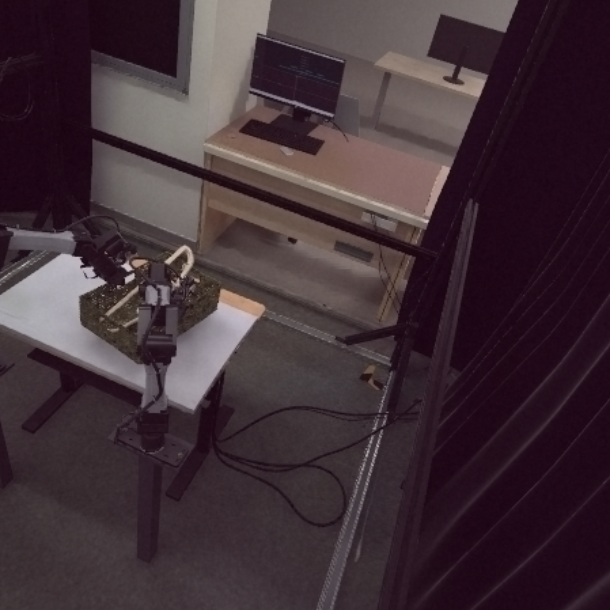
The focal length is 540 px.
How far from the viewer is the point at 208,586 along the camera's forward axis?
1.901 metres

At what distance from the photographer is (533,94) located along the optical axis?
200.6 cm

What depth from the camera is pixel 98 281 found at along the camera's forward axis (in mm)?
2005

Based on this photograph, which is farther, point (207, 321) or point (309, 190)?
point (309, 190)

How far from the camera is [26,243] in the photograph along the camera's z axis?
4.787 ft

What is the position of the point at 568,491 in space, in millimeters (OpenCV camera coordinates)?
(547, 386, 1131)

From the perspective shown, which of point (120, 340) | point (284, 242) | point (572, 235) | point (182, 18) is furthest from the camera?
point (284, 242)

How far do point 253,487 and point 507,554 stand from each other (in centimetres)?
115.5

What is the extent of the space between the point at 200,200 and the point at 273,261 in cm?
61.6

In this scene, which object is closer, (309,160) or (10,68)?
(10,68)

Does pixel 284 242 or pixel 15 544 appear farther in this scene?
pixel 284 242

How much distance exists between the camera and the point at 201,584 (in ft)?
6.232

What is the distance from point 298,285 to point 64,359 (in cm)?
173.9

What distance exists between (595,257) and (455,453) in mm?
863

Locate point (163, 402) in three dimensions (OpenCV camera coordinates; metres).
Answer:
(-0.369, 0.254, 1.412)

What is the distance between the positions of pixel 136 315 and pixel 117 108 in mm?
1654

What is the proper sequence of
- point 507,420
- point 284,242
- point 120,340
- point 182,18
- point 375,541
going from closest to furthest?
point 120,340 → point 507,420 → point 375,541 → point 182,18 → point 284,242

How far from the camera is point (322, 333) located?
9.696 feet

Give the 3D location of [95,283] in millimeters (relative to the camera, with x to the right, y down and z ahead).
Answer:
(-777, -82, 1997)

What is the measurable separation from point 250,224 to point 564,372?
2607mm

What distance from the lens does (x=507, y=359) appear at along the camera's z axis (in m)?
1.913

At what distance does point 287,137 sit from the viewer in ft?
10.000

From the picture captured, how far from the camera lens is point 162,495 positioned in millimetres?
2116
